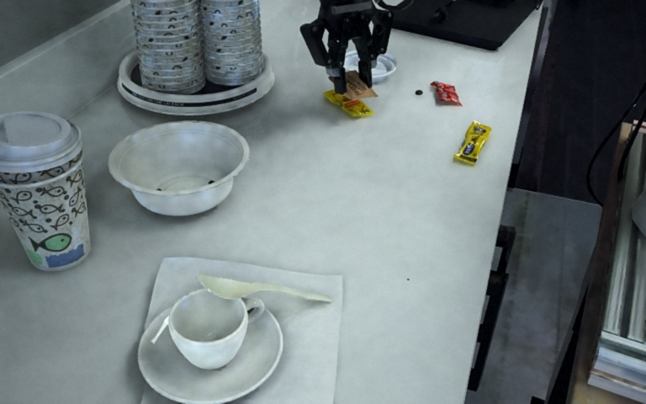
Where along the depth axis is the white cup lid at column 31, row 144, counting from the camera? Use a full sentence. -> Relative to the camera, the white cup lid at column 31, row 144 sits at a depth of 21.6 in.
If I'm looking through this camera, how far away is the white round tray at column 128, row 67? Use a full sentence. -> Seen from the camera, the white round tray at column 128, row 67 lies at a depth of 37.7 in.
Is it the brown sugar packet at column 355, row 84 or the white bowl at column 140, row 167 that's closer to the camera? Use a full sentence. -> Of the brown sugar packet at column 355, row 84 and the white bowl at column 140, row 167, the one in front from the camera's view is the white bowl.
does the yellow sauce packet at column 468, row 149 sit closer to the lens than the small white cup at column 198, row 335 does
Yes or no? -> no
